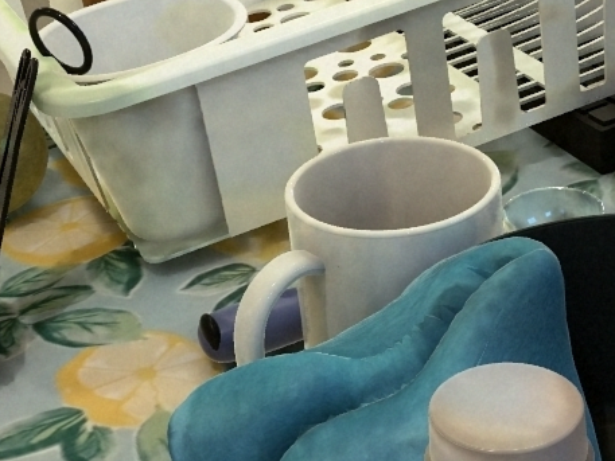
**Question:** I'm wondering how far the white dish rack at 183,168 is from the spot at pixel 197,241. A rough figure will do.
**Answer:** approximately 4 centimetres

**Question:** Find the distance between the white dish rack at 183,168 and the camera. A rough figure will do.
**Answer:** approximately 72 centimetres

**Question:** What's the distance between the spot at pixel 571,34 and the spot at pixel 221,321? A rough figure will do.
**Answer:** approximately 25 centimetres

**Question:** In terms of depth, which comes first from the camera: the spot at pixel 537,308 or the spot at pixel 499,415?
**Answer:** the spot at pixel 499,415

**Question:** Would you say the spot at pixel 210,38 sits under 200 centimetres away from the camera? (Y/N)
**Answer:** Y

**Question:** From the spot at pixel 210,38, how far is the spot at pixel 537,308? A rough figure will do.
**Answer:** approximately 35 centimetres

